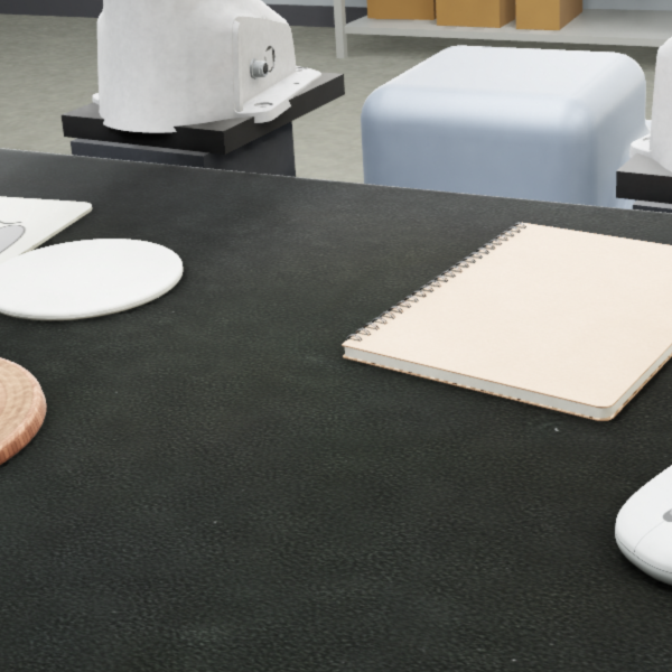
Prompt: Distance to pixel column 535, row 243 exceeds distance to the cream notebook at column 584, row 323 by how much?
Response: Roughly 11.4cm.

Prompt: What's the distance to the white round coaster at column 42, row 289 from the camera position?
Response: Roughly 83.0cm.

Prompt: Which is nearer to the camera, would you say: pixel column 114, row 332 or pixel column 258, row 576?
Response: Pixel column 258, row 576.

